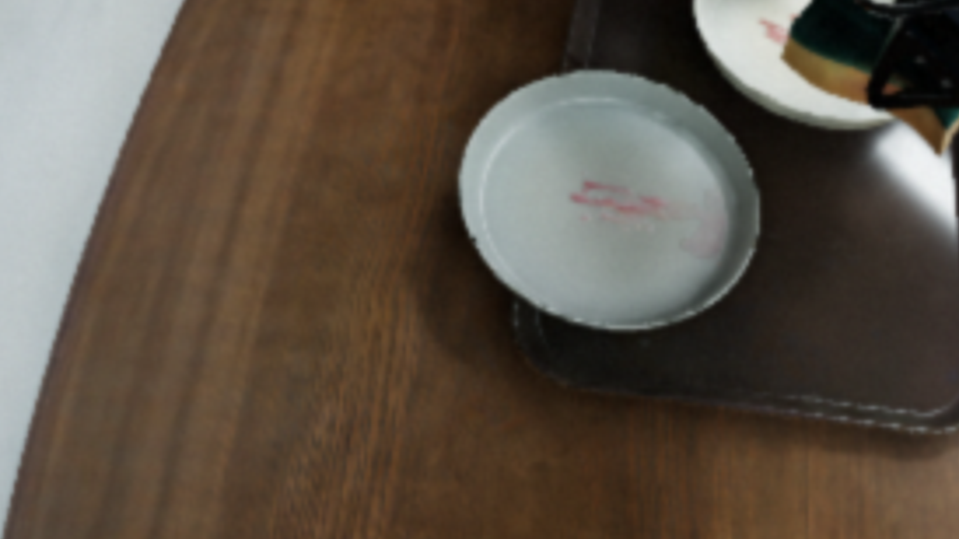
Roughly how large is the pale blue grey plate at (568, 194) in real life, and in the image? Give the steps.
True size ~ 18.4 cm
Edge pixels: (462, 199), (758, 199)
Apparent size = 758 - 462 = 296 px
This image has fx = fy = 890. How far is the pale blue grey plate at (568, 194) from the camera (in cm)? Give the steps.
Distance from the camera = focal length * true size / apparent size = 890 * 18.4 / 296 = 55.3 cm
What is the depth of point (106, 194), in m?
0.579
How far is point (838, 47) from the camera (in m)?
0.471
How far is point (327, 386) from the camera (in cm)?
51.1
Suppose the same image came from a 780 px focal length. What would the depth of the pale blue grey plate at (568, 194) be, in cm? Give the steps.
Distance from the camera = focal length * true size / apparent size = 780 * 18.4 / 296 = 48.5 cm
